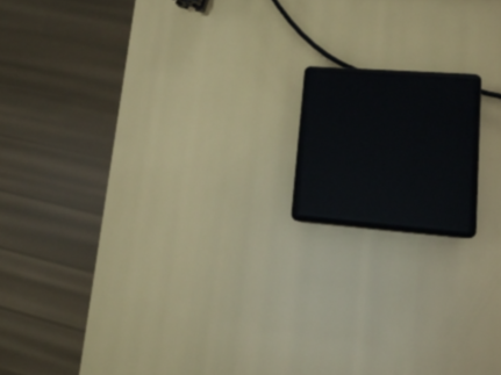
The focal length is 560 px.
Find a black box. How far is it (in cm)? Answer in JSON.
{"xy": [360, 127], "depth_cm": 39.9}
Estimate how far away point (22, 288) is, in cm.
126.4
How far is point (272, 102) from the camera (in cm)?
46.8
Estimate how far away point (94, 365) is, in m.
0.452
